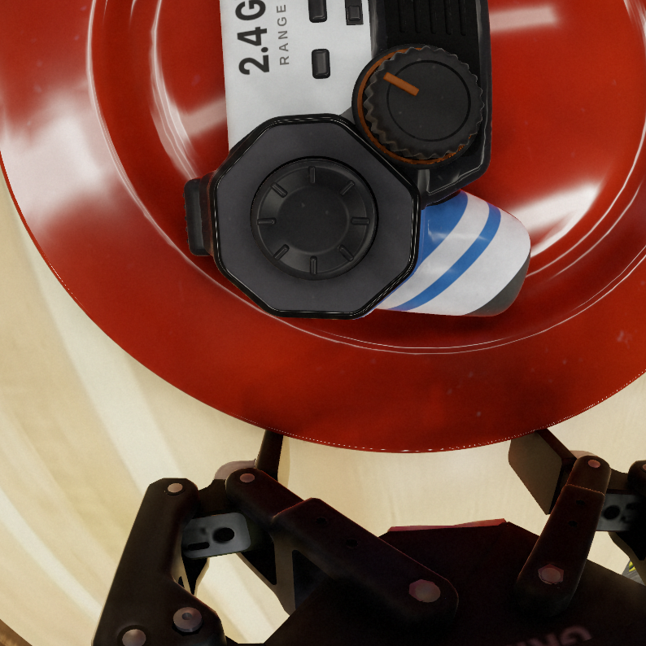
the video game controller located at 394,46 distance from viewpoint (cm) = 7.5
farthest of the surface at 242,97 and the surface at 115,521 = surface at 115,521
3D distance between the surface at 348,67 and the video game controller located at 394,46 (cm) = 1.1
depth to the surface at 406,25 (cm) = 7.2
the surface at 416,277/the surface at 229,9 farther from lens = surface at 416,277
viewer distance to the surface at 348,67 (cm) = 7.6
